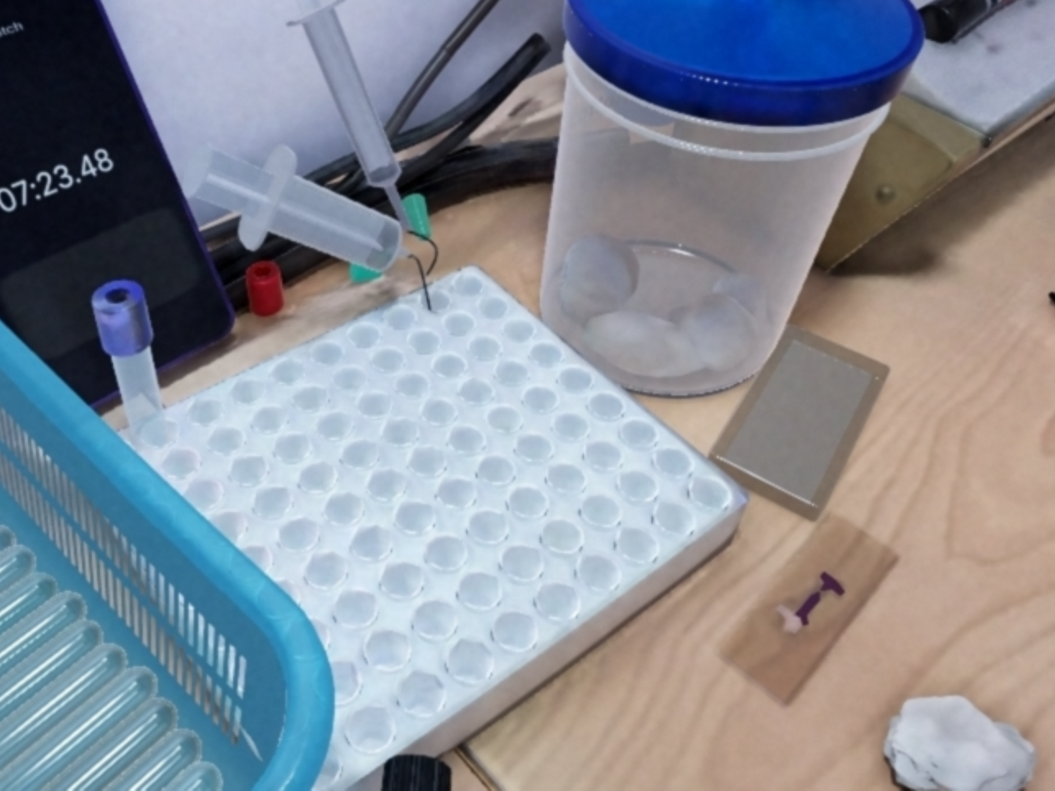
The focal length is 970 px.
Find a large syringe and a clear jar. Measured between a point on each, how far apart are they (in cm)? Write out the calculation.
Large syringe: at (299, 197), depth ≈ 31.4 cm
Clear jar: at (634, 202), depth ≈ 31.9 cm
Difference across the image ≈ 10.9 cm
Depth difference = 31.9 - 31.4 = 0.5 cm
Straight-line distance = √(difference across the image² + depth difference²) = √(10.9² + 0.5²) = 10.9 cm
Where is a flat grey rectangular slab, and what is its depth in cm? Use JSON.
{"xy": [775, 461], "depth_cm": 34.8}
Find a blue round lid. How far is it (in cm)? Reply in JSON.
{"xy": [675, 40], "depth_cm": 28.7}
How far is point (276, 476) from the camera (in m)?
0.320
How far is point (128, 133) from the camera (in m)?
0.346
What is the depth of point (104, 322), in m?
0.287
